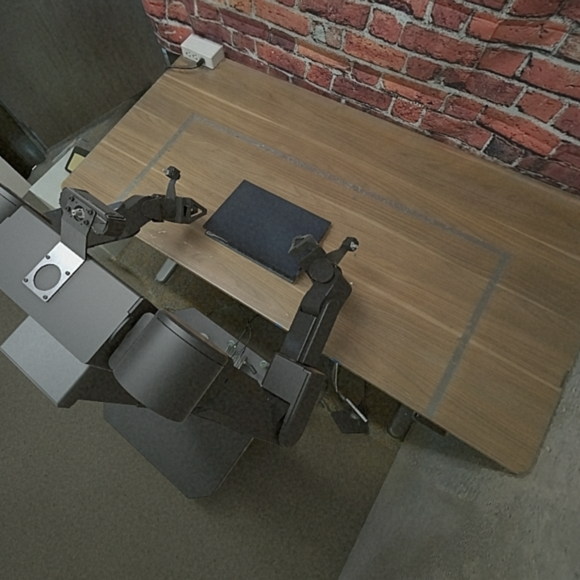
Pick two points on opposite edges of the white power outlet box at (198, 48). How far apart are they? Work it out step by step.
True span: about 14.9 cm
Edge pixels: (183, 42), (222, 59)
Span in pixels = sqrt((222 - 183)^2 + (59 - 42)^2) = 43 px
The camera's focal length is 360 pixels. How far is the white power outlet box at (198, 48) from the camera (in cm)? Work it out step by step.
Distance from the camera = focal length * true span / span in pixels = 360 * 14.9 / 43 = 124.7 cm
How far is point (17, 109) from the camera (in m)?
2.103
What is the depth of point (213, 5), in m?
1.161
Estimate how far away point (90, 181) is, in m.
1.176
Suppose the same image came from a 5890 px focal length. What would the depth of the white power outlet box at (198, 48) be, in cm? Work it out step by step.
Distance from the camera = focal length * true span / span in pixels = 5890 * 14.9 / 43 = 2041.0 cm
